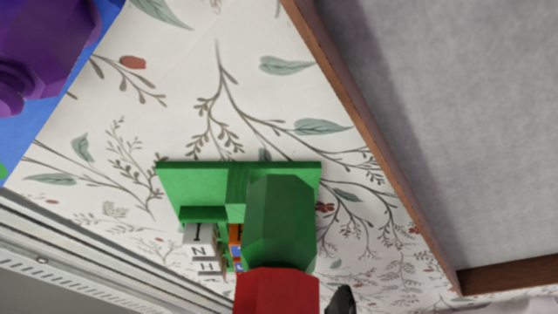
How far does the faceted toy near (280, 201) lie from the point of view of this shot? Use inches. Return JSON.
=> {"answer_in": 4.2}
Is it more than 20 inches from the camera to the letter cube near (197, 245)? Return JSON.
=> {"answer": false}
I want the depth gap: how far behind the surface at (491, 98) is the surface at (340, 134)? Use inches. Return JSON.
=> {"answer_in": 1.2}
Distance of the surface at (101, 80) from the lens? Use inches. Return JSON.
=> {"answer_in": 6.7}
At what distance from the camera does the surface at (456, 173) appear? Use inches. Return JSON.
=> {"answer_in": 8.7}
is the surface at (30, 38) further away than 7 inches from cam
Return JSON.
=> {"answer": false}
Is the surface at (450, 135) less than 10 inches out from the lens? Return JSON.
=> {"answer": true}
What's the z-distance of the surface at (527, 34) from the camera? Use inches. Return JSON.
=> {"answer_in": 5.7}
